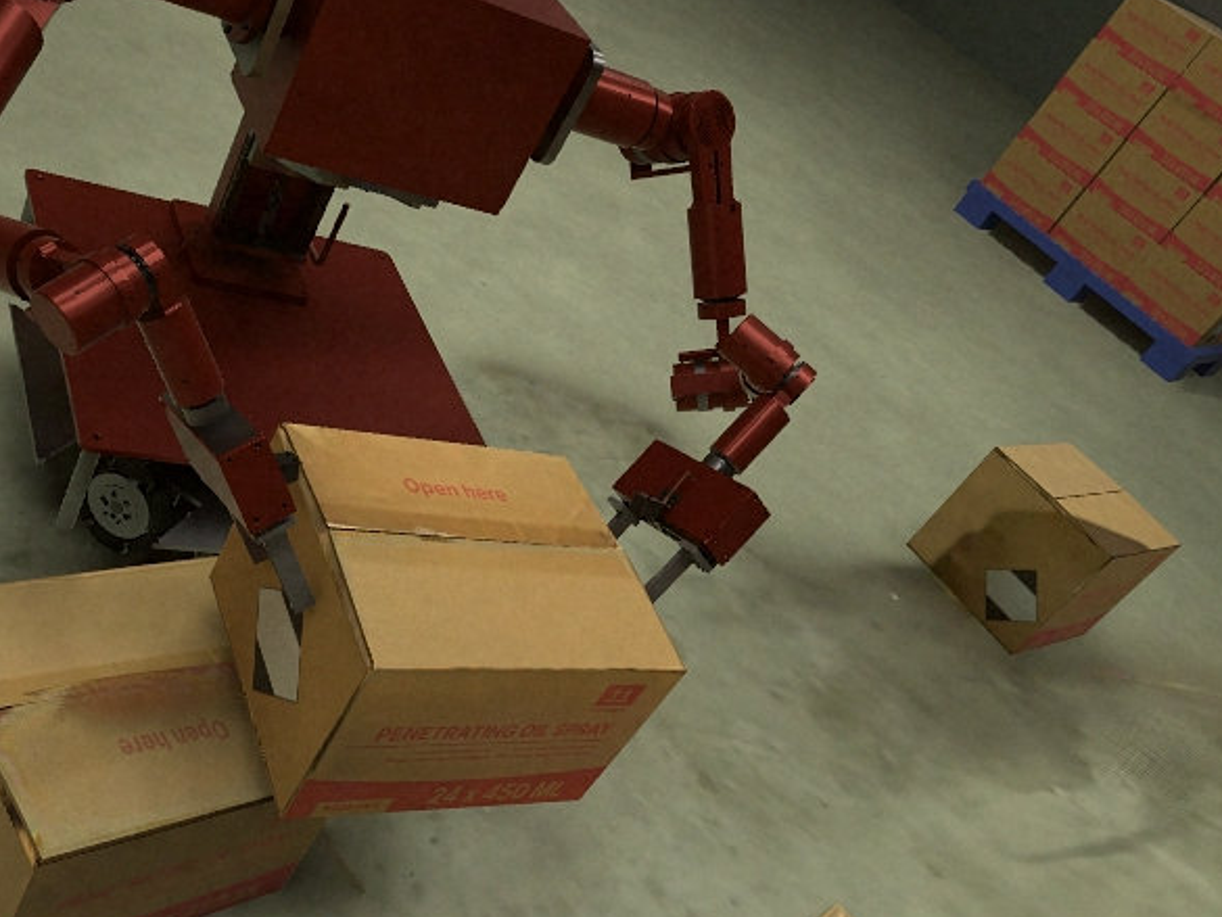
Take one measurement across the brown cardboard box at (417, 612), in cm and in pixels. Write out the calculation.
Physical size ≈ 41.6 cm
Edge pixels: (223, 624), (649, 598)
Size in the image = √((649 − 223)² + (624 − 598)²) = 427 px
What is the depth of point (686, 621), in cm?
210.4
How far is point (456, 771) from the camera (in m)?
1.19
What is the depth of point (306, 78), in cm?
129.9
